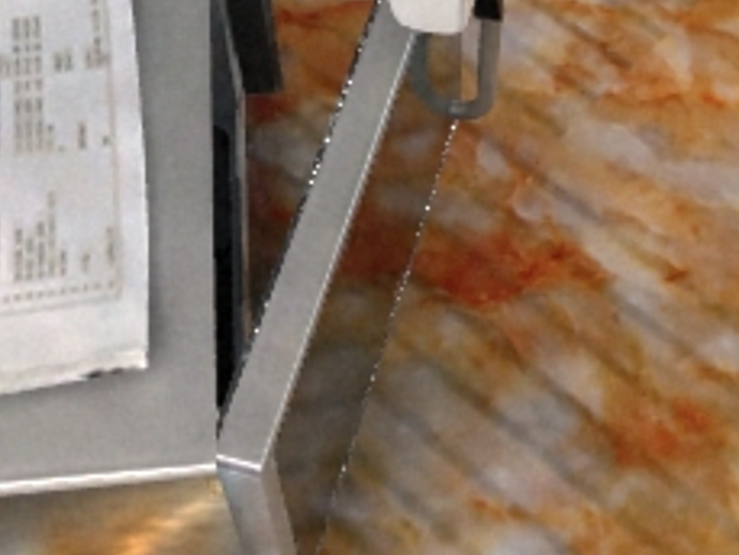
Query: Tell me which of point [437, 198] and the silver box-shaped appliance at pixel [233, 504] sits nearer to the lens.
Result: silver box-shaped appliance at pixel [233, 504]
Query: Tell me which of point [621, 546] and point [127, 79] sits nearer to the lens.
Result: point [127, 79]
Query: Tell me which of point [395, 59] and point [550, 327] sits nearer to the lens.
Result: point [395, 59]
Query: Tell me which of point [195, 356] and point [443, 111] sits nearer to the lens.
Result: point [195, 356]
Query: The silver box-shaped appliance at pixel [233, 504] to point [443, 111], how far (inches)? Round it. Digits only.
Result: 13
